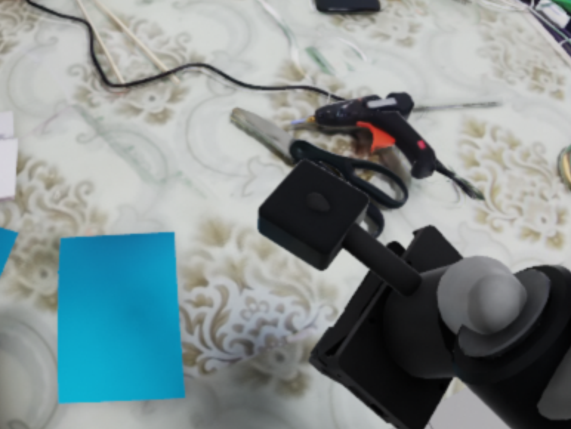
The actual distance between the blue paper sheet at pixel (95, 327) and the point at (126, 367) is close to 1.7 in.
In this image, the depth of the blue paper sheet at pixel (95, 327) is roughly 18.0 in.
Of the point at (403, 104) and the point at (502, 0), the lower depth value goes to the point at (403, 104).
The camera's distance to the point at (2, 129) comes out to 20.7 in.
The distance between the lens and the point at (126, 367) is 17.5 in.
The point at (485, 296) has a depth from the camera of 7.5 in.
